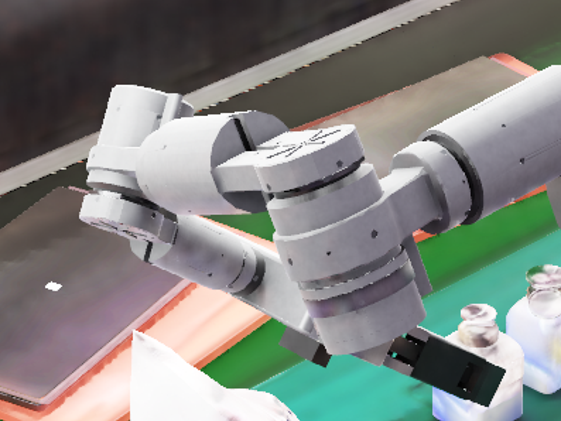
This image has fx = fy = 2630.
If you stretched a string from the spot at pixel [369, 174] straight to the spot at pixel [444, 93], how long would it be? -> 4 ft
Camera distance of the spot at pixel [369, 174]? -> 6 ft
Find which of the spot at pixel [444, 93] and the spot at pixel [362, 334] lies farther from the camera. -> the spot at pixel [444, 93]
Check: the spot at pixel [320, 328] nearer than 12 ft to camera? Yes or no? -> yes
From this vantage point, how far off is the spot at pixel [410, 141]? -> 9 ft
